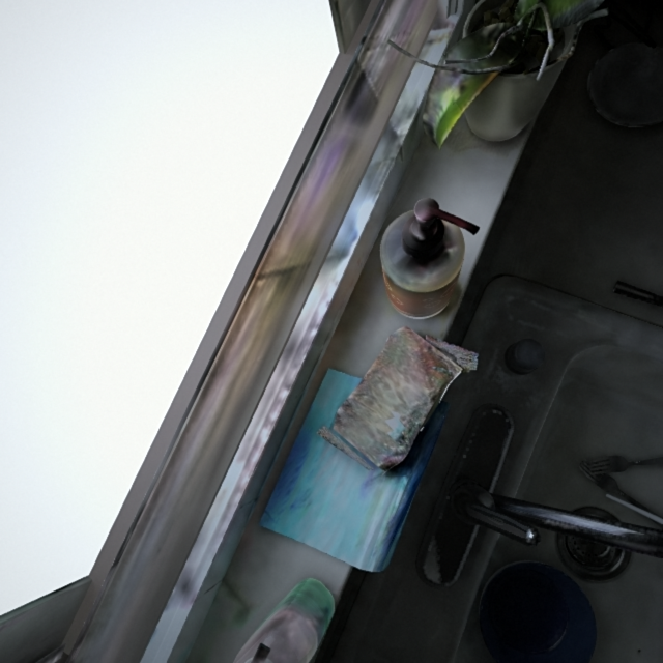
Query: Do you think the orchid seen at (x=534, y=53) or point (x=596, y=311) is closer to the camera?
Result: the orchid seen at (x=534, y=53)
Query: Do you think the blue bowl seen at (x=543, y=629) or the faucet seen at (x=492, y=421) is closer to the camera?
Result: the faucet
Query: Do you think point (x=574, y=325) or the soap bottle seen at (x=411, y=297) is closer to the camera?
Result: the soap bottle seen at (x=411, y=297)
